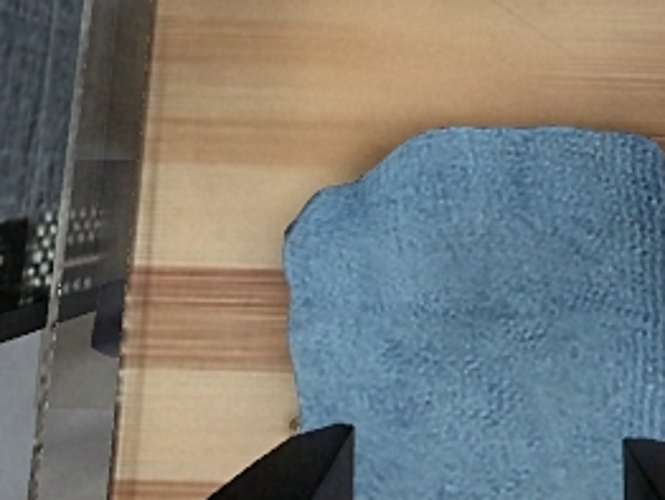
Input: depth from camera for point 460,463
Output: About 0.156 m
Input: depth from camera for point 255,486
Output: About 0.095 m
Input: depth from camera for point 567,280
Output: About 0.140 m
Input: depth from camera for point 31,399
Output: About 0.844 m
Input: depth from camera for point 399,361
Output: About 0.158 m
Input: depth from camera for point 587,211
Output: About 0.135 m
